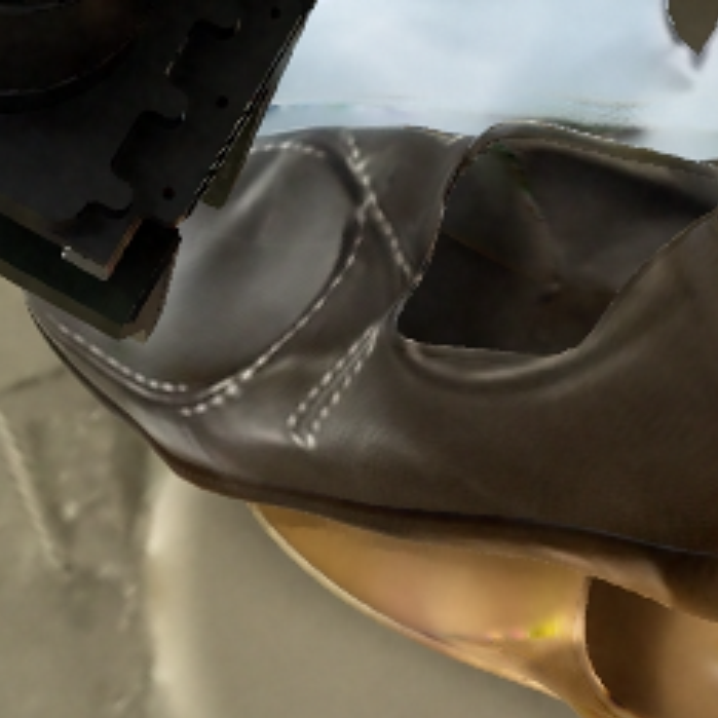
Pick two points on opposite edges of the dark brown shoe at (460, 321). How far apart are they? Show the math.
Physical span ≈ 11.5 cm
Endpoints: (405, 538), (512, 120)
Span in the image = √((512 − 405)² + (538 − 120)²) = 431 px
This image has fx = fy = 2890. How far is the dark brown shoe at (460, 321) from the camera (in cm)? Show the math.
Distance = focal length × physical span / span in the image = 2890 × 11.5 / 431 = 77.1 cm
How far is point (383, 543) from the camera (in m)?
0.804
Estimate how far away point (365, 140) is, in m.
0.772
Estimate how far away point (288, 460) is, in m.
0.774
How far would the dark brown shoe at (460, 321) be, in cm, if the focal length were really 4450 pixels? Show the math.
Distance = focal length × physical span / span in the image = 4450 × 11.5 / 431 = 118.7 cm
